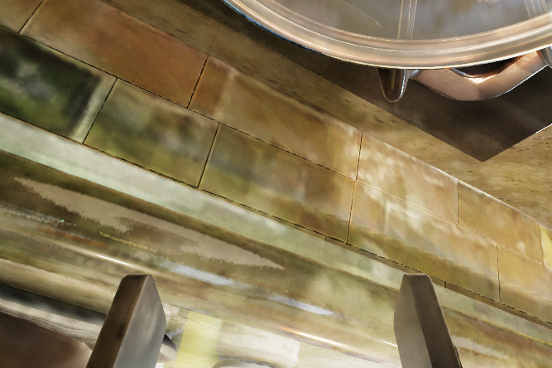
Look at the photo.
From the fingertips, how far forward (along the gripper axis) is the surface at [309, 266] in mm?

The surface at [309, 266]: 52 mm.

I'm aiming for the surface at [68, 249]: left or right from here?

left

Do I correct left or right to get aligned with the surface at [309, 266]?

Looks like right.

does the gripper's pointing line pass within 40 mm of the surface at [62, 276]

Nope

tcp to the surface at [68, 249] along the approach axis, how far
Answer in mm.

Looks like 27 mm.

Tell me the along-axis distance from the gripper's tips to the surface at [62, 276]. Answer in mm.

Around 27 mm to go.

